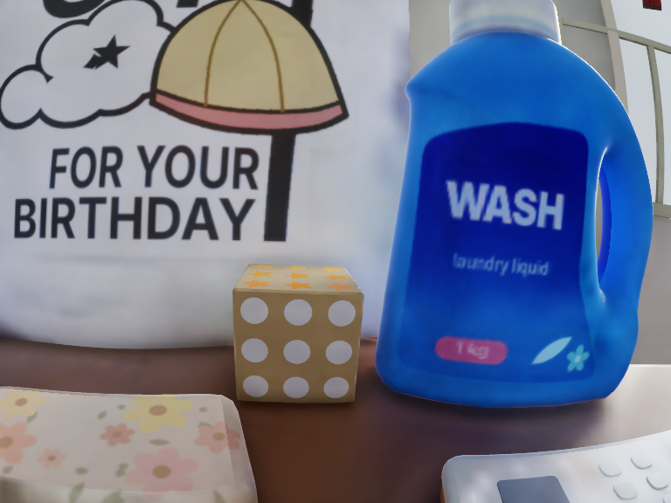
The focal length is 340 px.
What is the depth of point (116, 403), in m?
0.098
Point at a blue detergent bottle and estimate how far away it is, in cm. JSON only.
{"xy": [474, 331], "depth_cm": 13.8}
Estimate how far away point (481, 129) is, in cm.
12.8
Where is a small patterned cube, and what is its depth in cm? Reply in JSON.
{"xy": [280, 306], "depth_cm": 14.1}
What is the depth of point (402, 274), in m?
0.154
